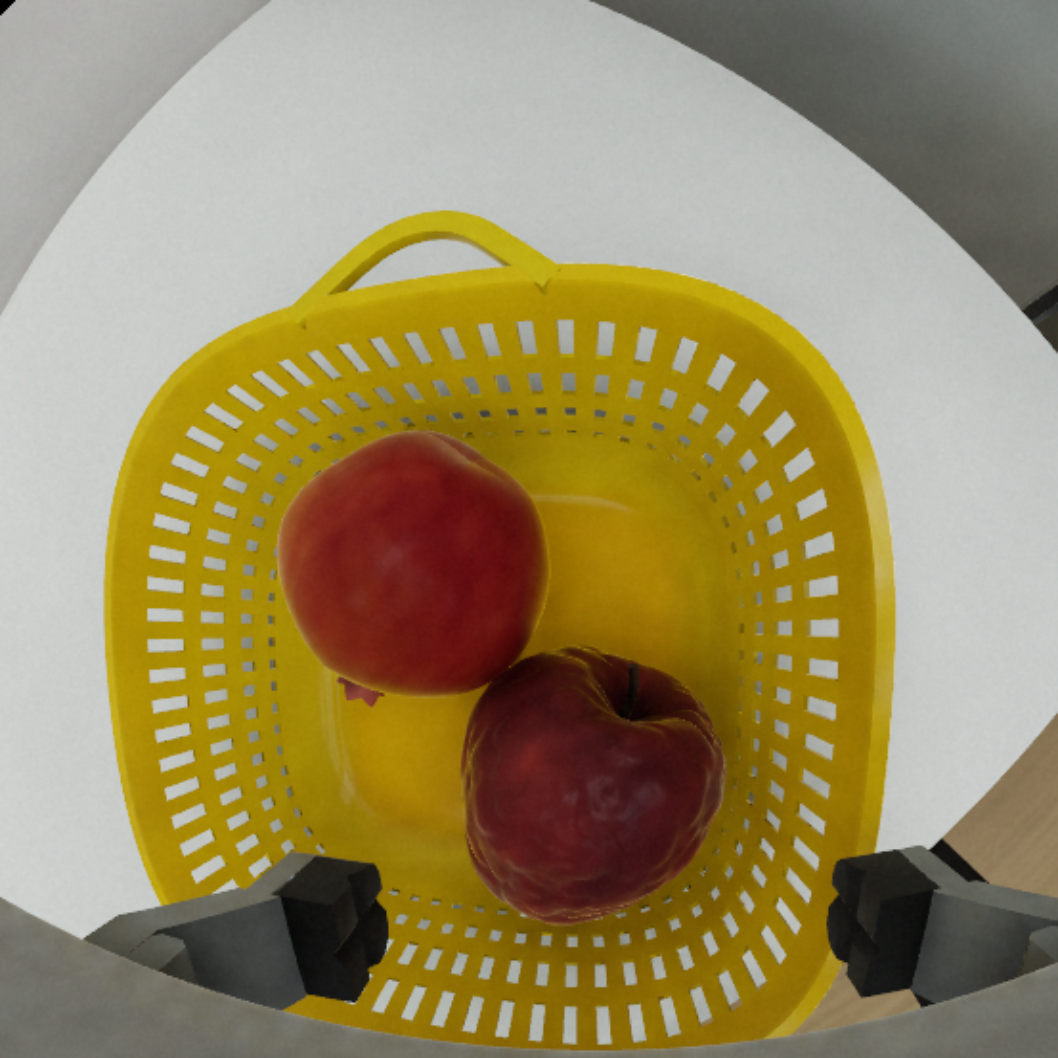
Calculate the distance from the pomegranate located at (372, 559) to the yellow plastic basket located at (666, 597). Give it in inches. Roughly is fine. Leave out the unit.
4
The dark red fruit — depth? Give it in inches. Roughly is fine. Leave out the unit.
5
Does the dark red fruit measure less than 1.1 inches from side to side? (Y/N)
N
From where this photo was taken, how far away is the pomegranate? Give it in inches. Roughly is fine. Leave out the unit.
5
